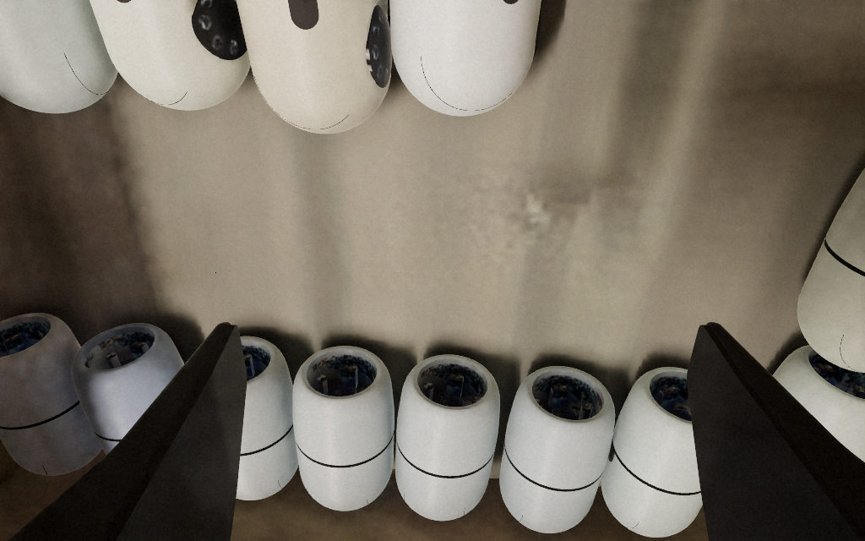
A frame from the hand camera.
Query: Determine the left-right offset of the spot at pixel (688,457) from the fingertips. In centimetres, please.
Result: right by 14.7
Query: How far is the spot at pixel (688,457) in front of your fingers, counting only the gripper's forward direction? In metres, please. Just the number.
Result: 0.184
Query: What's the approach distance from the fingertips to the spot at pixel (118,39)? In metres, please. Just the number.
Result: 0.204
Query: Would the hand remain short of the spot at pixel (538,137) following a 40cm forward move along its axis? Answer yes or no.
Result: No.
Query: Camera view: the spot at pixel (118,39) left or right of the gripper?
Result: left
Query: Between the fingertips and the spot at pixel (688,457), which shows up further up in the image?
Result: The fingertips.
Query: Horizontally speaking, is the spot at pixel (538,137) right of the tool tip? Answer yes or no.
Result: Yes.
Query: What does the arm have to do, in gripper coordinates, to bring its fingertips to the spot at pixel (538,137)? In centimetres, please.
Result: right by 5.3 / down by 4.5 / forward by 25.5
